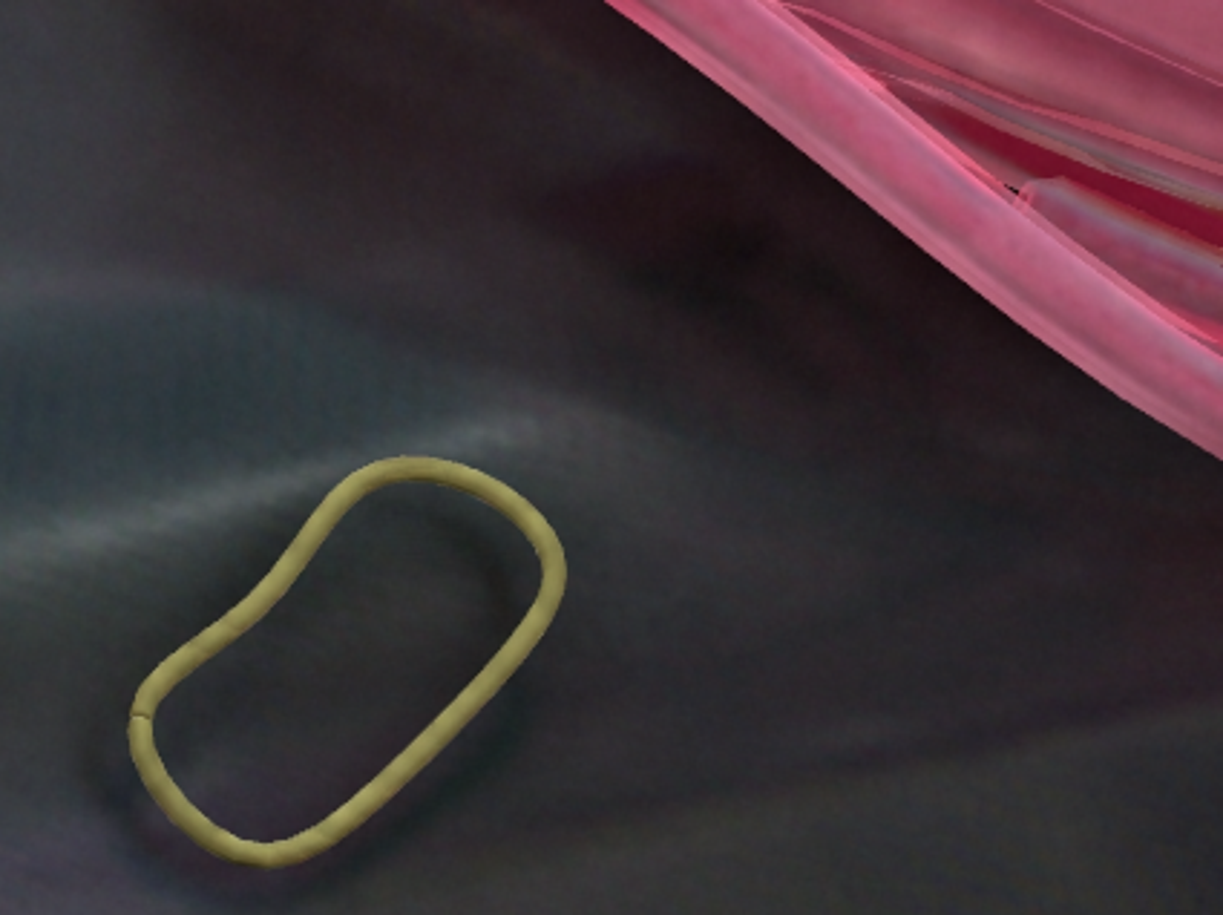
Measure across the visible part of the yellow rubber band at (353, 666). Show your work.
Real span: about 1.8 cm
Opposite edges: (264, 578), (439, 750)
Span in the image = sqrt((439 - 264)^2 + (750 - 578)^2) = 245 px
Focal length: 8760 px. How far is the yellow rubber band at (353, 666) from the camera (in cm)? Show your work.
Distance = focal length * real span / span in the image = 8760 * 1.8 / 245 = 64.4 cm
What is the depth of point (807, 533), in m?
0.62
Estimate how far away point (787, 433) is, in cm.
63.0
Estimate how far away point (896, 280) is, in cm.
63.8
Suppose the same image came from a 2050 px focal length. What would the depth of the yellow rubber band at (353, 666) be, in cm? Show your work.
Distance = focal length * real span / span in the image = 2050 * 1.8 / 245 = 15.1 cm
